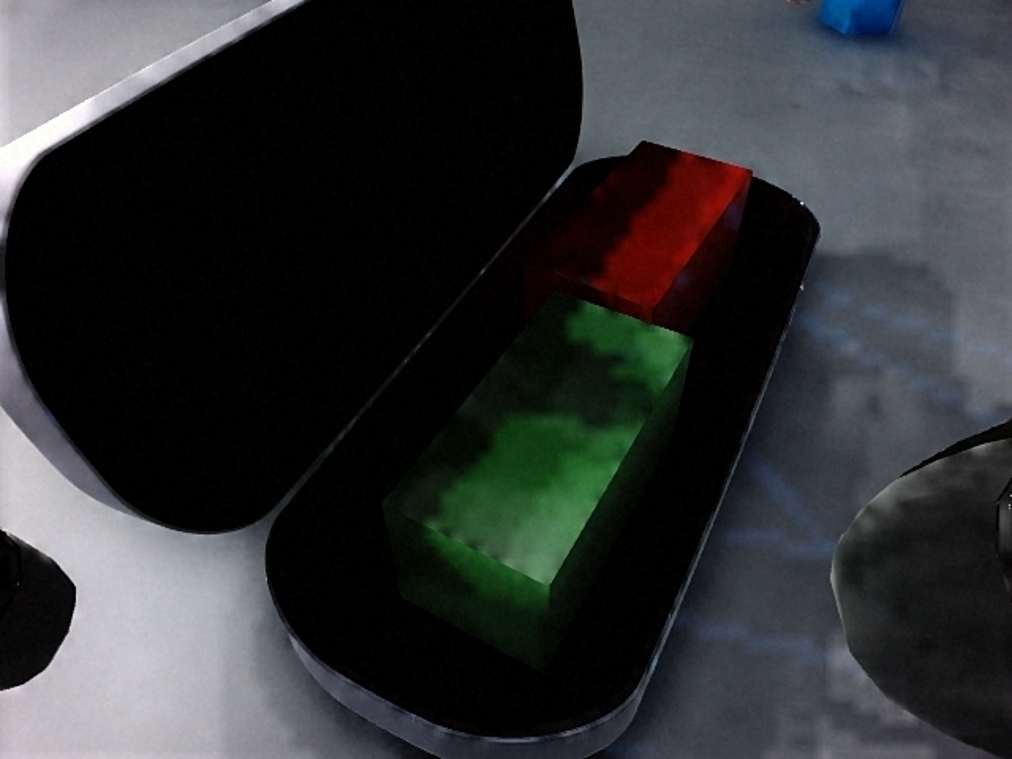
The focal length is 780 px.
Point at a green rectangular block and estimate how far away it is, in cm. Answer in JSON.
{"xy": [525, 494], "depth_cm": 12.1}
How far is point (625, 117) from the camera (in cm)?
27.2
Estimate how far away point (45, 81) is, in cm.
29.3
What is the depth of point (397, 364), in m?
0.158
